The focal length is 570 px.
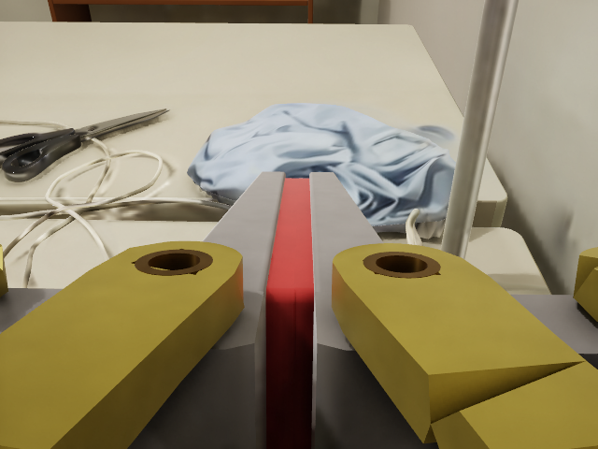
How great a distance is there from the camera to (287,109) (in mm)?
599

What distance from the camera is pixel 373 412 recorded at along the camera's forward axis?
42 millimetres

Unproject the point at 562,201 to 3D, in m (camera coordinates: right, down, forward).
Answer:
(0.319, -0.028, 0.691)

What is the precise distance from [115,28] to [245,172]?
59.5 centimetres

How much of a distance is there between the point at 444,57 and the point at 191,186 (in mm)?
960

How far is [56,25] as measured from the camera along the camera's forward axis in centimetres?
94.1

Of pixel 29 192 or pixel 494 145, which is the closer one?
pixel 29 192

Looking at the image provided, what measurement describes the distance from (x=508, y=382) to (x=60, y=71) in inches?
32.92

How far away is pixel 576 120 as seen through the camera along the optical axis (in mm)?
657

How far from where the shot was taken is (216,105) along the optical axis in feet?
2.215

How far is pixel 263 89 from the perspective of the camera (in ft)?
2.349

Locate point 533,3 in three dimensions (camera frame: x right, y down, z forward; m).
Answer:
(0.324, -0.306, 0.789)

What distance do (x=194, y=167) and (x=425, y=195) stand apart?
0.682 ft

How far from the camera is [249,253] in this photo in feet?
0.200

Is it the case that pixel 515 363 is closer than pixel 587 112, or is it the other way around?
pixel 515 363

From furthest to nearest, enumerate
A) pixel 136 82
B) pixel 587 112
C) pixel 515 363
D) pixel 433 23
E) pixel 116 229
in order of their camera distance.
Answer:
pixel 433 23
pixel 136 82
pixel 587 112
pixel 116 229
pixel 515 363

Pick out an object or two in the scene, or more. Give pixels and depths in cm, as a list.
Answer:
- grey thread stand pole [483,114]: 32.8 cm
- black-handled scissors [44,149]: 55.7 cm

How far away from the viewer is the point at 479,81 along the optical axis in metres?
0.319
